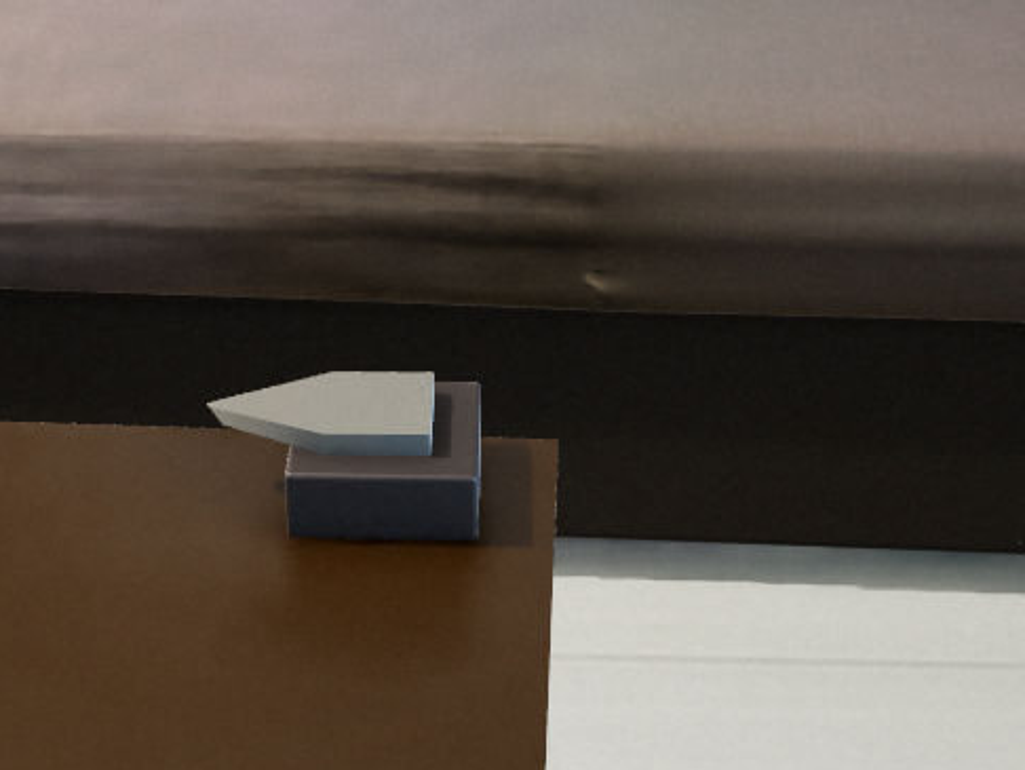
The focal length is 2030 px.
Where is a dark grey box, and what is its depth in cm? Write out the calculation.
Location: (420, 486)
Opposite edges: (286, 460), (480, 460)
Apparent size = 480 - 286 = 194 px
Physical size ≈ 10.0 cm
Depth = focal length × physical size / apparent size = 2030 × 10.0 / 194 = 104.6 cm
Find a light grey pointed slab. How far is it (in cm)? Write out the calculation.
Location: (325, 408)
Opposite edges: (215, 413), (432, 413)
Apparent size = 432 - 215 = 217 px
Physical size ≈ 11.6 cm
Depth = focal length × physical size / apparent size = 2030 × 11.6 / 217 = 108.5 cm
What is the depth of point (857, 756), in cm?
151.1
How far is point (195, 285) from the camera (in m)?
1.56
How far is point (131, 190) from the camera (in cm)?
151.4
